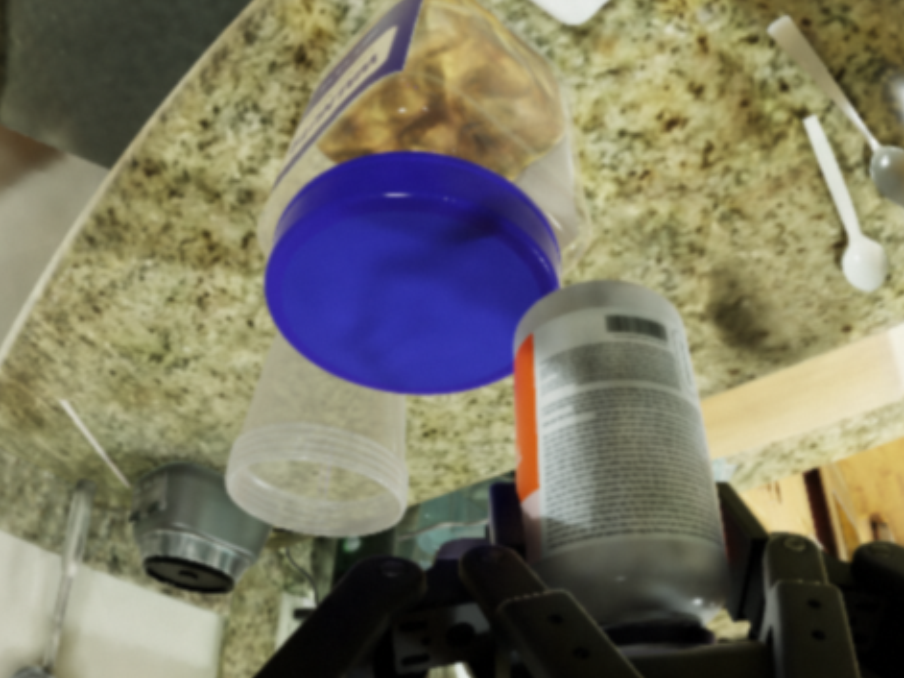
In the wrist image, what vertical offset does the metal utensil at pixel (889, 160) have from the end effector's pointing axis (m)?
0.134 m up
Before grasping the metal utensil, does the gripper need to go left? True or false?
False
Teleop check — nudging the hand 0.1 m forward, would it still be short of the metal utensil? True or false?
True
